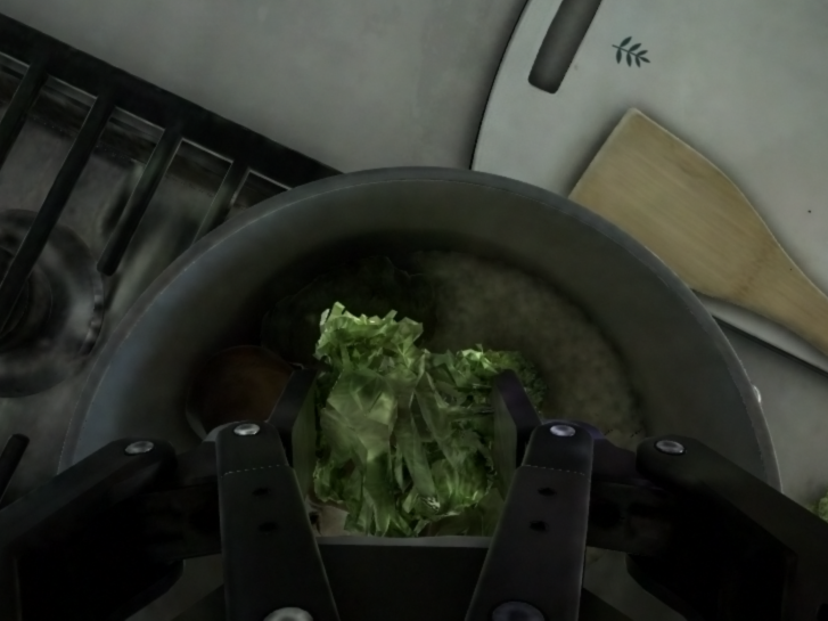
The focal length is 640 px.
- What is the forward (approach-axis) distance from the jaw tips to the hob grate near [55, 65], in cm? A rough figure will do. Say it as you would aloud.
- fifteen centimetres
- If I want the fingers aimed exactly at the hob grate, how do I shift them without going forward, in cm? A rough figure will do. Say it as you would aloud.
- left sixteen centimetres, up ten centimetres
